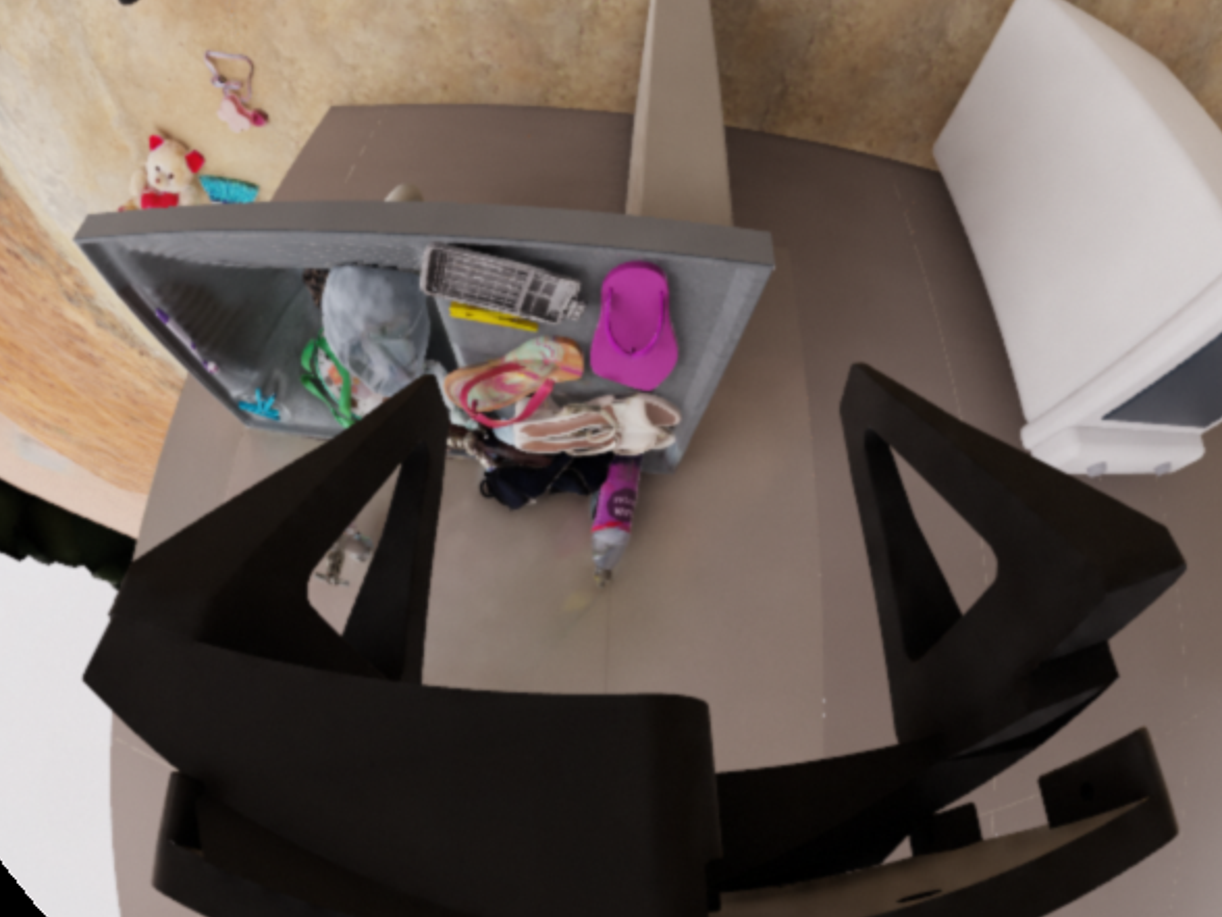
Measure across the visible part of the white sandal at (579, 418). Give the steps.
True size ≈ 22.0 cm
Opposite edges: (521, 420), (681, 415)
Size in pixels = √((681 - 521)² + (420 - 415)²) = 160 px
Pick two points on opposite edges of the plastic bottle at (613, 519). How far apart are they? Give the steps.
True size ≈ 18.7 cm
Opposite edges: (605, 569), (624, 455)
Size in pixels = √((624 - 605)² + (569 - 455)²) = 116 px
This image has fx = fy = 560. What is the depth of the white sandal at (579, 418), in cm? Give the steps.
Distance from the camera = focal length · true size / size in pixels = 560 · 22.0 / 160 = 77.0 cm
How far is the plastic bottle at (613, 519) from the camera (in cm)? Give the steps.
Distance from the camera = focal length · true size / size in pixels = 560 · 18.7 / 116 = 90.3 cm
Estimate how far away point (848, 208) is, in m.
1.39
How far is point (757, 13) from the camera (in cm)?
116.3
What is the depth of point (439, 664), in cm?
77.6
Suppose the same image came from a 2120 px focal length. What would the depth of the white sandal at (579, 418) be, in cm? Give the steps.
Distance from the camera = focal length · true size / size in pixels = 2120 · 22.0 / 160 = 291.5 cm
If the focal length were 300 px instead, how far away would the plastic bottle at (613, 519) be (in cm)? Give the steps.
Distance from the camera = focal length · true size / size in pixels = 300 · 18.7 / 116 = 48.4 cm
